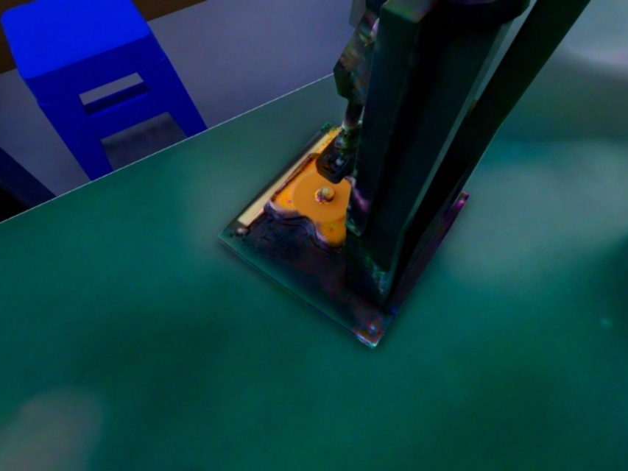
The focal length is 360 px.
> Find the distance between point (277, 172) and the red-handled hand press at (350, 238). Give it in centimetres.
14 centimeters
> Find the distance between point (316, 189) and the blue stool at (110, 33). Give it in centimetres.
73 centimeters
> Find the distance between point (428, 155) and point (182, 335). Give it in centimetres.
20 centimeters
> Find the distance between point (204, 212) and point (522, 280). Give it in centimetres.
24 centimeters
> Could you estimate how far the red-handled hand press at (350, 238) is from the camera, in centimetres?
19 centimeters
> depth from camera for point (428, 155)
Give it in centimetres.
12 centimeters
> What's the depth of the blue stool at (110, 33) in this frame, in centimetres?
75 centimeters
